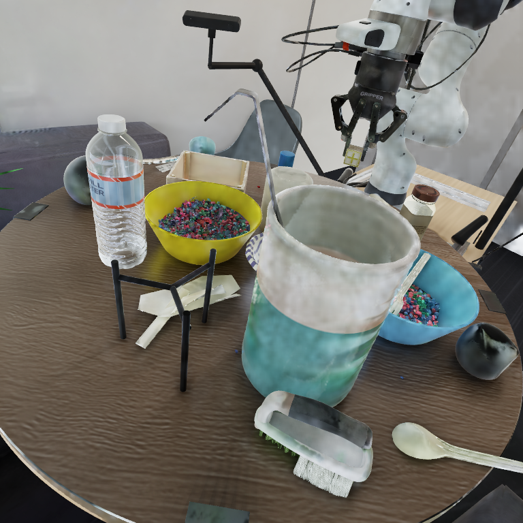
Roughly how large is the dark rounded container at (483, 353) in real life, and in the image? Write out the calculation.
True span ≈ 6.7 cm
Opposite edges: (465, 370), (503, 332)
Span in pixels = sqrt((503 - 465)^2 + (370 - 332)^2) = 54 px
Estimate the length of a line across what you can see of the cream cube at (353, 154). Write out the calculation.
True span ≈ 4.0 cm
Opposite edges: (350, 166), (356, 145)
Span in pixels = sqrt((356 - 350)^2 + (166 - 145)^2) = 22 px
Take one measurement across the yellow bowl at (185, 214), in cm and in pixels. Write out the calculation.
True span ≈ 15.8 cm
Opposite edges: (148, 223), (260, 223)
Span in pixels = 260 - 148 = 112 px
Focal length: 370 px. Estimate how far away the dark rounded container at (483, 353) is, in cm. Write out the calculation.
Depth = focal length * true span / span in pixels = 370 * 6.7 / 54 = 45.9 cm
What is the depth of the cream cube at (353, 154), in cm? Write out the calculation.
Depth = focal length * true span / span in pixels = 370 * 4.0 / 22 = 67.3 cm
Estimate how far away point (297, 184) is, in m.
0.575
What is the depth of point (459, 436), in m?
0.381
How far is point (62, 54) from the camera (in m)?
1.476
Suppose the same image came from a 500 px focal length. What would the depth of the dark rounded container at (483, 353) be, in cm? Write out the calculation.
Depth = focal length * true span / span in pixels = 500 * 6.7 / 54 = 62.0 cm
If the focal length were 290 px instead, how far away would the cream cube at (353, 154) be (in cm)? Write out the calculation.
Depth = focal length * true span / span in pixels = 290 * 4.0 / 22 = 52.7 cm
